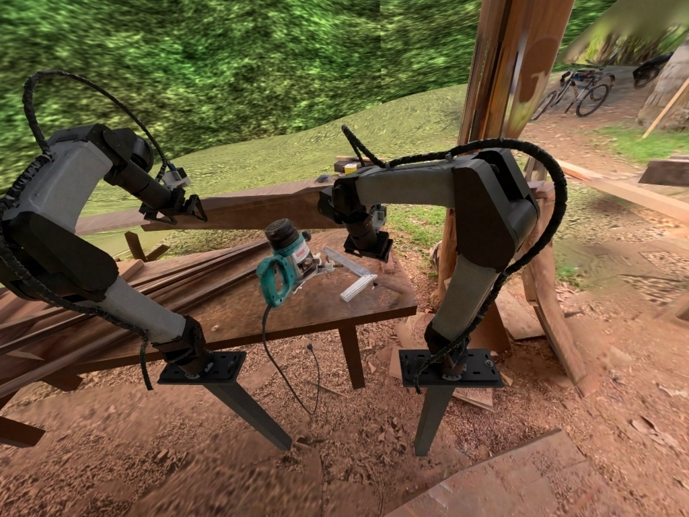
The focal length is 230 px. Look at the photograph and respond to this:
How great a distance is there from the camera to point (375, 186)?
0.373m

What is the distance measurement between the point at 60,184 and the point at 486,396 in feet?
5.077

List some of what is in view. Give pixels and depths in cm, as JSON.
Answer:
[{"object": "steel try square", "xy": [347, 296], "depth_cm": 72.7}, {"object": "dark wood strip", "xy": [203, 261], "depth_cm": 95.3}, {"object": "black power cord", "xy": [264, 318], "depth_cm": 67.4}]

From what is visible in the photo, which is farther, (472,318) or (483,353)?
(483,353)

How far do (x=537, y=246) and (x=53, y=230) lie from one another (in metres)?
0.614

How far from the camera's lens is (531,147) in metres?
0.241

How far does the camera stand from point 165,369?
604 mm

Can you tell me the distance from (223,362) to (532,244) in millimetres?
1149

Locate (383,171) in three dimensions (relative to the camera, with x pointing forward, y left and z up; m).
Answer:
(0.364, -0.063, 0.138)

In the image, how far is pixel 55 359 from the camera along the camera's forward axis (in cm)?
68.1

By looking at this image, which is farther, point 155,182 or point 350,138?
point 155,182

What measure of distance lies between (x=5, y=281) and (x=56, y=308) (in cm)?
73.7

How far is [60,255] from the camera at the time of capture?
304 millimetres

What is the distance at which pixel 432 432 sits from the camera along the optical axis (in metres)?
0.774

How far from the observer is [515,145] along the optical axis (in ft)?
0.809

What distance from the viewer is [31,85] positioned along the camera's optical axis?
345mm

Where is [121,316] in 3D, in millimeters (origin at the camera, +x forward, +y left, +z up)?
(407, 396, -102)

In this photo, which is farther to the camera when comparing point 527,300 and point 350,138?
point 527,300
